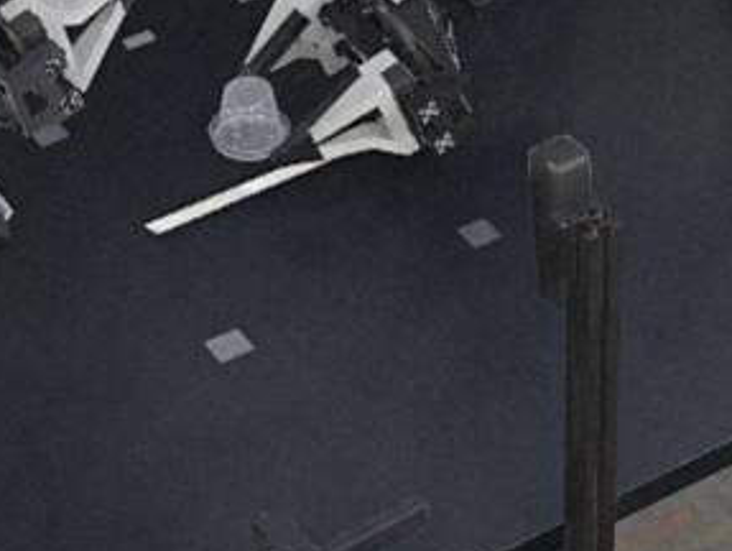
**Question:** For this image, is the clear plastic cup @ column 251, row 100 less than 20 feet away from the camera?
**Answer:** Yes

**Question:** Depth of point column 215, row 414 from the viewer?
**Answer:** 6.7 feet

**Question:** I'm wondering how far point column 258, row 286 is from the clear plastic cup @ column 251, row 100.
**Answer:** 0.4 feet

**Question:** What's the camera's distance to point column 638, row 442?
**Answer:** 6.6 feet

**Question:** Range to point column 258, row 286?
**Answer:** 6.9 feet

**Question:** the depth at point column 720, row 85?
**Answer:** 7.3 feet

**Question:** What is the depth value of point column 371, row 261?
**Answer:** 7.0 feet

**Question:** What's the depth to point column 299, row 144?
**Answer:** 6.9 feet

